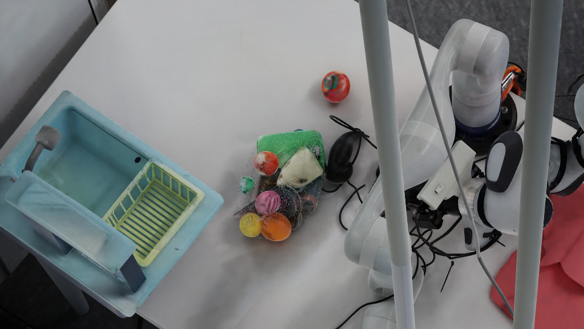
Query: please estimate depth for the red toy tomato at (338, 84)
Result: 12.4 ft
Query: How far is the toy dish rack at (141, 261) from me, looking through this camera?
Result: 11.8 ft
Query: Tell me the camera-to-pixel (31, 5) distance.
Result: 12.3 ft
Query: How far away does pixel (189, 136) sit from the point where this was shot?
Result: 12.5 ft
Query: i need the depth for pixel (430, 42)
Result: 15.3 ft
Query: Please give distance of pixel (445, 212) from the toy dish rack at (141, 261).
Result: 1.9 ft
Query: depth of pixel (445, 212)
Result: 11.7 ft
